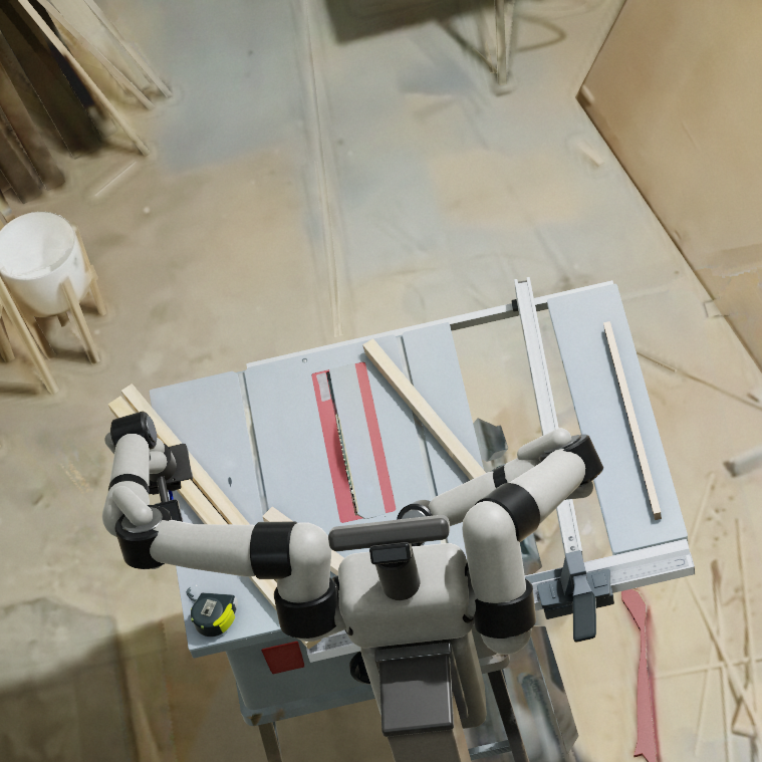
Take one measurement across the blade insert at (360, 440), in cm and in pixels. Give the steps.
Actual span ~ 10.2 cm
Endpoints: (325, 448), (381, 436)
Apparent span = sqrt((381 - 325)**2 + (448 - 436)**2) = 57 px
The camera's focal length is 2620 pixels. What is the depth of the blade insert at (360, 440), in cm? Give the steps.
Distance from the camera = focal length * actual span / apparent span = 2620 * 10.2 / 57 = 468.8 cm
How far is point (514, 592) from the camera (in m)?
3.969
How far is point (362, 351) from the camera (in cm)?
478.7
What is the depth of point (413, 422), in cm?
469.2
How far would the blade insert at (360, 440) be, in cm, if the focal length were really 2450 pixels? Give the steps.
Distance from the camera = focal length * actual span / apparent span = 2450 * 10.2 / 57 = 438.4 cm
